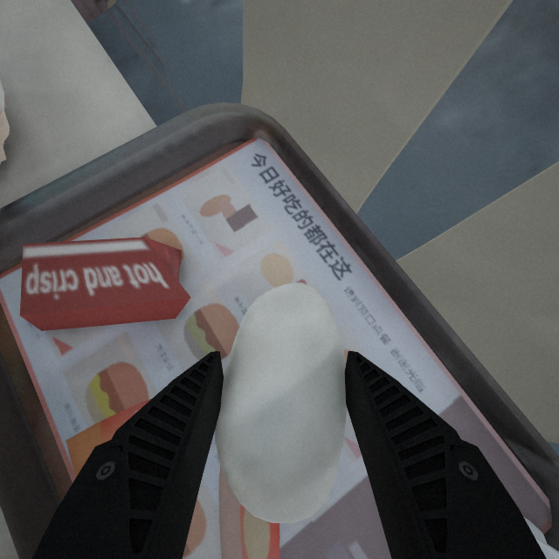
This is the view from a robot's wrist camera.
depth of point 262,410: 11 centimetres.
depth reading for the red box at 63,285: 14 centimetres.
point 233,507 depth (from camera): 14 centimetres.
point 377,359 or point 187,154 in front: Point 377,359.
point 527,506 depth: 15 centimetres.
viewer distance to point 265,234: 19 centimetres.
